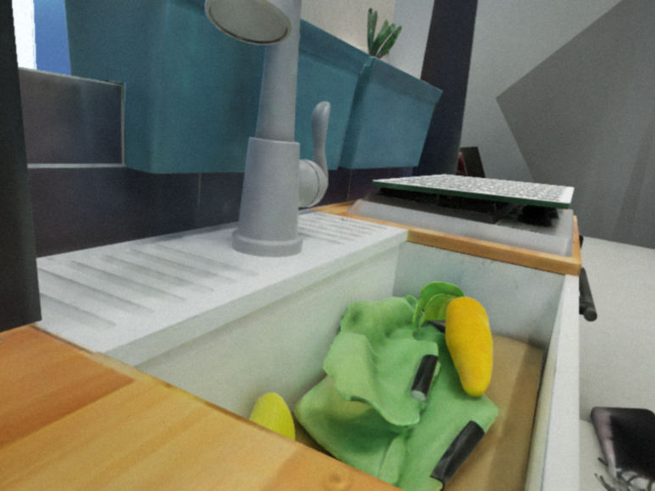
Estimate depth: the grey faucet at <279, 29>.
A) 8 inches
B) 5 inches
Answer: A
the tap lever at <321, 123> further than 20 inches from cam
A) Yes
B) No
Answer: B
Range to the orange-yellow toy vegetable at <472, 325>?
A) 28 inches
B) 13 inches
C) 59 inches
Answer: B
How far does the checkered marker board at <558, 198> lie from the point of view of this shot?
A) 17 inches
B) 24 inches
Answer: A
